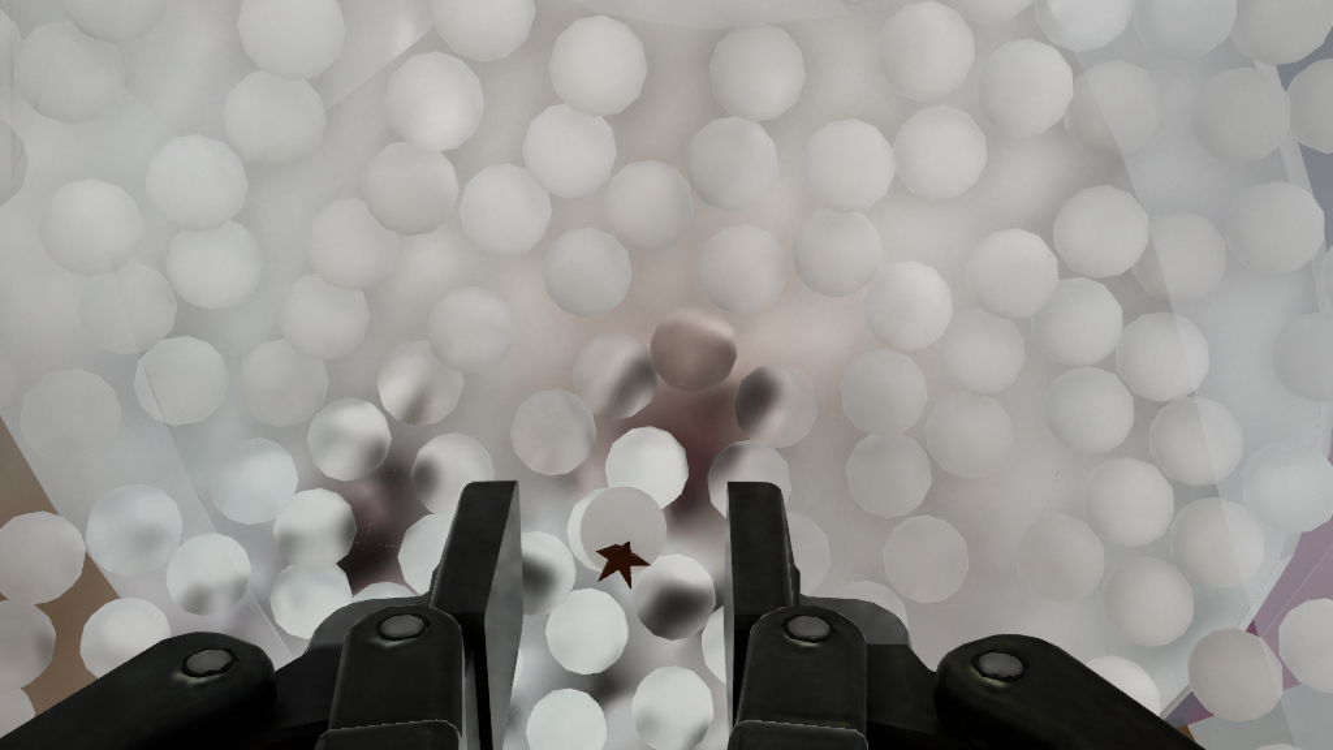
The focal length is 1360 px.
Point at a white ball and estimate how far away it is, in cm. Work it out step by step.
Location: (624, 547)
Edge pixels: (623, 486), (623, 576)
Size in pixels = 576 - 486 = 90 px
Actual size ≈ 1.3 cm
Depth = focal length × actual size / size in pixels = 1360 × 1.3 / 90 = 19.6 cm
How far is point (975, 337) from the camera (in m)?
0.19
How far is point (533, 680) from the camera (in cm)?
22.8
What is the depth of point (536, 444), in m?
0.20
